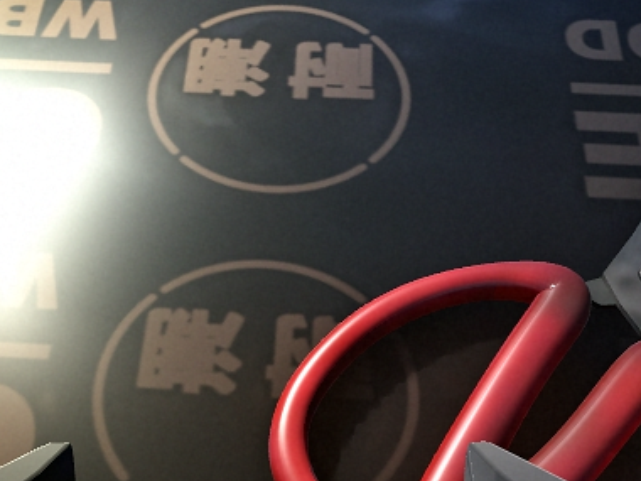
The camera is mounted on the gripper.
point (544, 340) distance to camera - 21.4 cm.
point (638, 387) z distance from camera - 20.8 cm.
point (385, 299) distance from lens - 21.9 cm.
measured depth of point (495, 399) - 20.5 cm.
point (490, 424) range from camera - 20.2 cm.
